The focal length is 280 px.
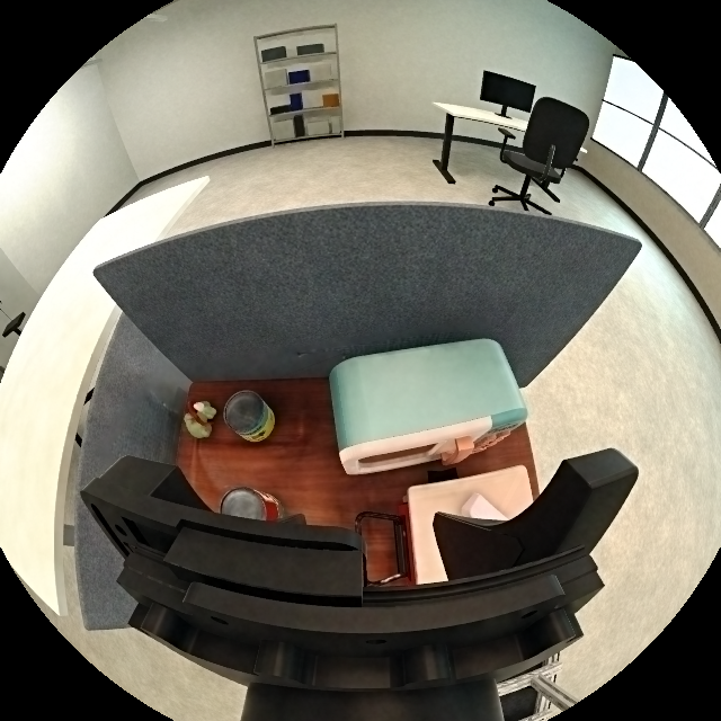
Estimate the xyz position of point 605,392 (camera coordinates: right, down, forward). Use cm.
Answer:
(131.9, 17.3, 109.1)

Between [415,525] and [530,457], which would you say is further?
[530,457]

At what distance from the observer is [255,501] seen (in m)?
0.284

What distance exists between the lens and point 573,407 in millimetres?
1068

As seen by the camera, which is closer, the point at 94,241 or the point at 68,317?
the point at 68,317

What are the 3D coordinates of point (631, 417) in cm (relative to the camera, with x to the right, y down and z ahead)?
(149.5, 31.4, 100.2)

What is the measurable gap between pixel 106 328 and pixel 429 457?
74.8 centimetres

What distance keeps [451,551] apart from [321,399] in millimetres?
346

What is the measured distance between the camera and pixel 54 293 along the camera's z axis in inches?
23.29

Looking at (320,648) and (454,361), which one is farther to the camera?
(454,361)

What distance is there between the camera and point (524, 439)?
384 mm

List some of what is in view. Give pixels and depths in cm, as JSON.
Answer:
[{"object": "green plush toy", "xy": [198, 427], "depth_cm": 38.4}, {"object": "teal toy microwave", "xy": [400, 416], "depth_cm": 25.9}]

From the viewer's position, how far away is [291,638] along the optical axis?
0.070ft

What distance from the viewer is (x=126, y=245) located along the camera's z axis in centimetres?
65.5

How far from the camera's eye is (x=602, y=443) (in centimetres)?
96.0

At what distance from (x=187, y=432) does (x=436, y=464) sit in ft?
1.338

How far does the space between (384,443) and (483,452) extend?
8.69 inches

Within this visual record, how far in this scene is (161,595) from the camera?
2.4 cm
